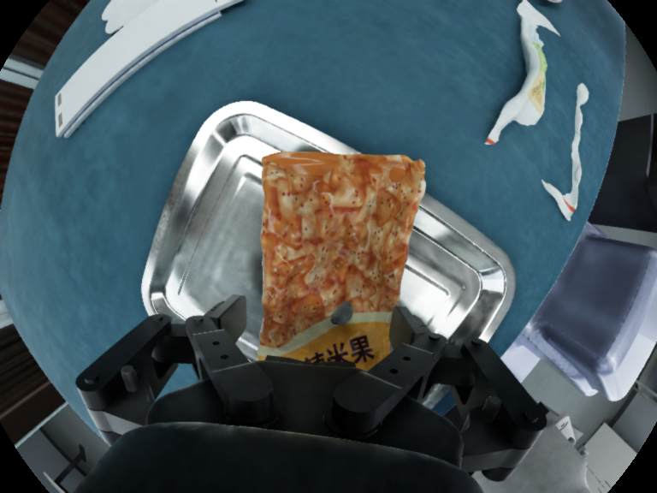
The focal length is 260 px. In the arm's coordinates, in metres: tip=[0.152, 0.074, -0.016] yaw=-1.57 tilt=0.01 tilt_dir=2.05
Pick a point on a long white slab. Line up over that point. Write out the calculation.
Long white slab: at (114, 62)
Going straight down, the gripper lands at: (319, 307)
Offset right in the picture ≈ -0.202 m
Offset up in the picture ≈ 0.194 m
Picture right, in the arm's axes = (cos(yaw), sin(yaw)) = (cos(-1.57), sin(-1.57)) = (0.001, -1.000)
Picture up, in the arm's axes = (-sin(yaw), cos(yaw)) = (1.000, 0.001)
Move = offset right × picture right + offset up × picture up = -0.202 × (0.001, -1.000) + 0.194 × (1.000, 0.001) = (0.194, 0.202) m
Goal = tip + move = (0.152, 0.074) + (0.194, 0.202) = (0.346, 0.276) m
Distance to move = √(0.194² + 0.202²) = 0.280 m
Lined up before the move (within 0.02 m)? 0.280 ≥ 0.02, so no
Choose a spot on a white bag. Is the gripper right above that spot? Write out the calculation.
White bag: at (522, 109)
Going straight down, the gripper lands at: (319, 307)
Offset right in the picture ≈ 0.142 m
Offset up in the picture ≈ 0.155 m
Picture right, in the arm's axes = (cos(yaw), sin(yaw)) = (cos(-1.57), sin(-1.57)) = (0.001, -1.000)
Picture up, in the arm's axes = (-sin(yaw), cos(yaw)) = (1.000, 0.001)
Move = offset right × picture right + offset up × picture up = 0.142 × (0.001, -1.000) + 0.155 × (1.000, 0.001) = (0.155, -0.142) m
Goal = tip + move = (0.152, 0.074) + (0.155, -0.142) = (0.307, -0.068) m
Distance to move = √(0.155² + (-0.142)²) = 0.210 m
Lined up (within 0.02 m)? 0.210 ≥ 0.02, so no
